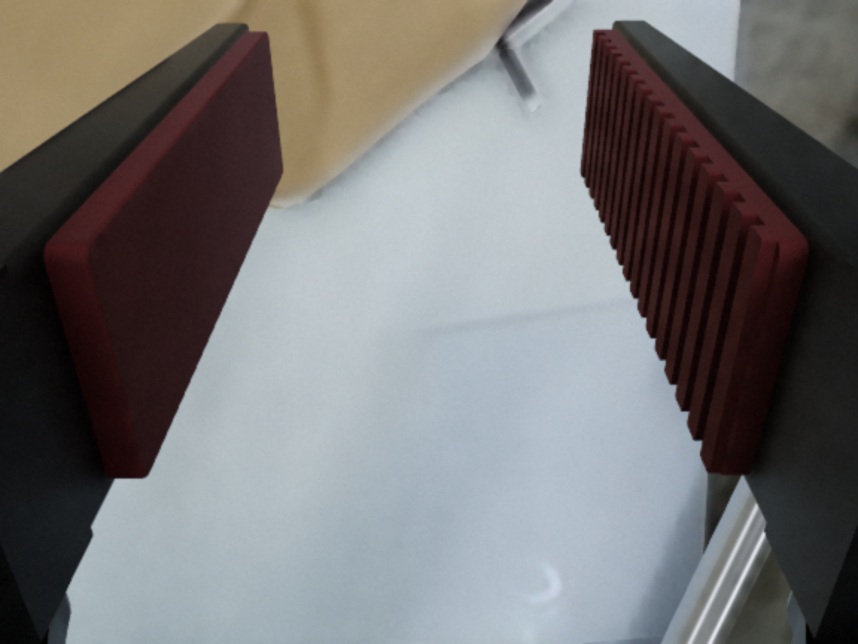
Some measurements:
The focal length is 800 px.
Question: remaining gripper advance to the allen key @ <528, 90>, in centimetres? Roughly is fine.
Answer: 12cm from the fingertips.

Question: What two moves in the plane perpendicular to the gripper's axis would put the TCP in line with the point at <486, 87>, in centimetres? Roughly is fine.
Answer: Move 2cm right and 3cm down.

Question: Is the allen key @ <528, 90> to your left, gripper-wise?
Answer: No.

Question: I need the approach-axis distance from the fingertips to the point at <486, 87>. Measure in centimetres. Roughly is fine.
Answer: 13cm.

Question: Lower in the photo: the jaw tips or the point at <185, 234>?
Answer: The point at <185, 234> is lower in the photo.

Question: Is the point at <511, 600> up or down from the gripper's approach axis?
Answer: Move the gripper down.

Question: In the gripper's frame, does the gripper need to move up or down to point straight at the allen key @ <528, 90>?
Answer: Go down.

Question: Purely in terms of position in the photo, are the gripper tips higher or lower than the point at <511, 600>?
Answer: In the photo, the gripper tips appear higher than the point at <511, 600>.

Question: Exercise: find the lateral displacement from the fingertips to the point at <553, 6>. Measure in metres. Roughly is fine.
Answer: 0.04m right, more or less.

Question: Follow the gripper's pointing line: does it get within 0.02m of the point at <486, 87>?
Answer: No.

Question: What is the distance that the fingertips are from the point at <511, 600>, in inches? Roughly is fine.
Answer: Something like 7in.

